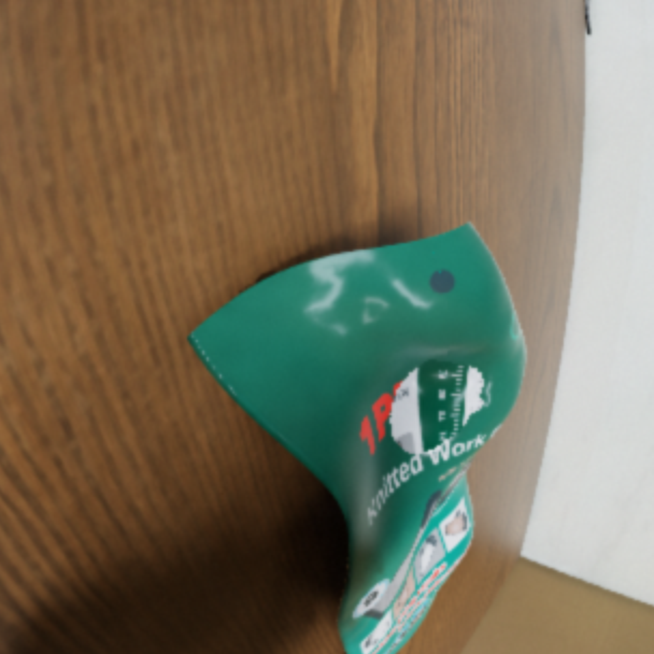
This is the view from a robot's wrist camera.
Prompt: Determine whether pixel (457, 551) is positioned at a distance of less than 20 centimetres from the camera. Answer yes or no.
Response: No.

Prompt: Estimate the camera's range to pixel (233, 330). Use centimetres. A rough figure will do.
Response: Approx. 13 centimetres.

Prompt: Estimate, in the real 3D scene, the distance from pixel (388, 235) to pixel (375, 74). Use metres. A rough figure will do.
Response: Approx. 0.06 metres.

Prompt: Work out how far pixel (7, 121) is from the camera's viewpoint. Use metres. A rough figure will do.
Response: Approx. 0.08 metres.

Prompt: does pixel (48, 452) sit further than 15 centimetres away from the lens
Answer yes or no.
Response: No.

